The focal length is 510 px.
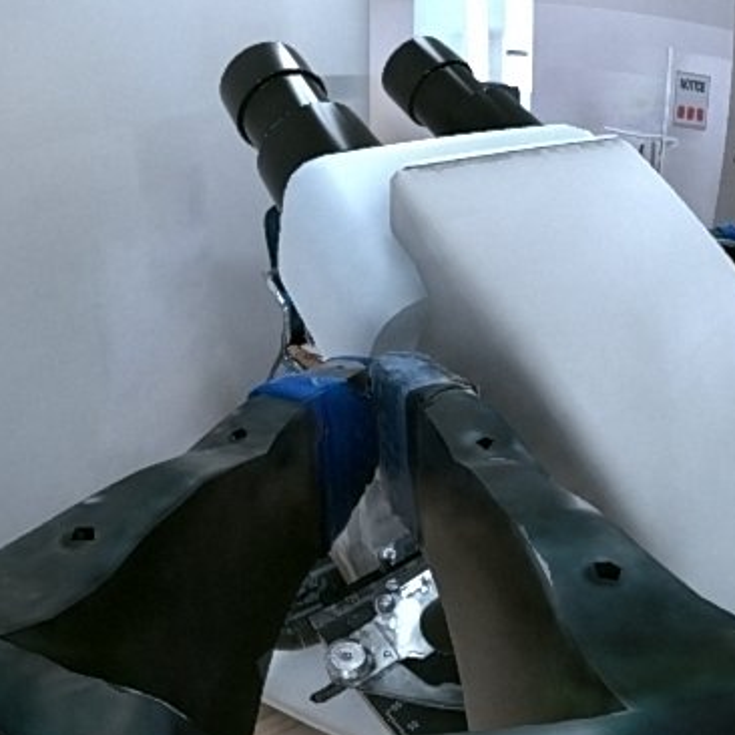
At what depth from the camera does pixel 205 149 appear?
1.22 meters

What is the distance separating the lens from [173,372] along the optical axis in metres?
1.28

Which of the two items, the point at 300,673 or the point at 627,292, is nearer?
the point at 627,292

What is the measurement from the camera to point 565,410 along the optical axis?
0.07 metres

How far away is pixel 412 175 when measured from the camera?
0.09 m

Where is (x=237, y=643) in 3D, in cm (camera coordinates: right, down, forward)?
(-1.5, 3.3, 5.3)

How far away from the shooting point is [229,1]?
111.3 cm

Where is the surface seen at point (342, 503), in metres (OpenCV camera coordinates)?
(-0.004, 0.022, 0.080)

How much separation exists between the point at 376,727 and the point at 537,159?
1.064 ft

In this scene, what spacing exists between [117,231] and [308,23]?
1170mm

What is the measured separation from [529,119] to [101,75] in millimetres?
1027

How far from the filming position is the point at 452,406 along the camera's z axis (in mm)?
63

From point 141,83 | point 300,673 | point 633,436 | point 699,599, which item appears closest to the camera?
point 699,599

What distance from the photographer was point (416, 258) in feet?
0.29

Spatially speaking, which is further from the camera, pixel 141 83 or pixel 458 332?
pixel 141 83

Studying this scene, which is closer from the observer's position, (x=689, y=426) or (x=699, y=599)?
(x=699, y=599)

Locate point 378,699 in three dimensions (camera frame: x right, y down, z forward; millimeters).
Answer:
(1, 125, 164)

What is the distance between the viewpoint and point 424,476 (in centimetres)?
6.9

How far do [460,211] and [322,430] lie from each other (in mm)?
45

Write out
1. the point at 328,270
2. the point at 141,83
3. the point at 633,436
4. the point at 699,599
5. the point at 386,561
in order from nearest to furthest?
the point at 699,599, the point at 633,436, the point at 328,270, the point at 386,561, the point at 141,83

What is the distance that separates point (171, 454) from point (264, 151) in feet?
4.35

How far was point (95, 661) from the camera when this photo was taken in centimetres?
2.8

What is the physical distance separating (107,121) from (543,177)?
1066mm
